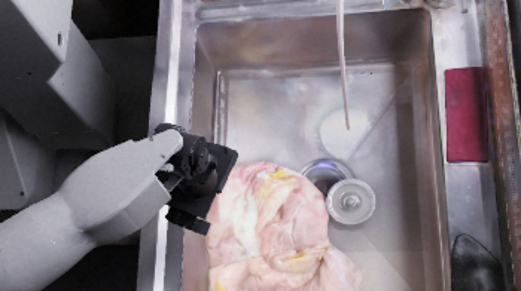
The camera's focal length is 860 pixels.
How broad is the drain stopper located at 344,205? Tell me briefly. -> In reality, the drain stopper located at 344,205 is 0.09 m wide.
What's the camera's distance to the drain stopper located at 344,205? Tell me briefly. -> The distance between the lens and the drain stopper located at 344,205 is 1.55 m.
